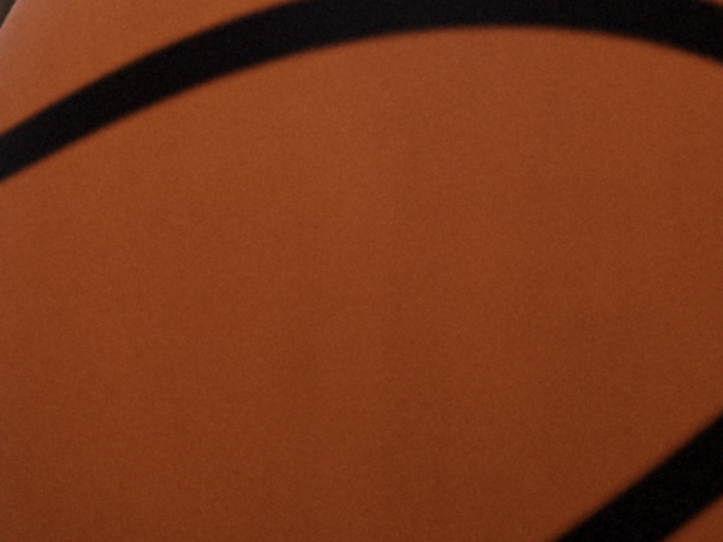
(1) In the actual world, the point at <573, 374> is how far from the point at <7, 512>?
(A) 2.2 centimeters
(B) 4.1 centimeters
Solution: (B)
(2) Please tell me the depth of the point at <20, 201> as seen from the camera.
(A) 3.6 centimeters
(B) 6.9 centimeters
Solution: (B)
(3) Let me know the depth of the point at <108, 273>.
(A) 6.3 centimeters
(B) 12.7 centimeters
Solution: (A)
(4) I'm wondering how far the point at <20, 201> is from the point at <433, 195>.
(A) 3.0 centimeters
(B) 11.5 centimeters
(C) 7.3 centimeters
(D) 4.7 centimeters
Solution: (A)
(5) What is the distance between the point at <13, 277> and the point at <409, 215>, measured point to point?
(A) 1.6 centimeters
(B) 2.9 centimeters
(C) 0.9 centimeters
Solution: (B)
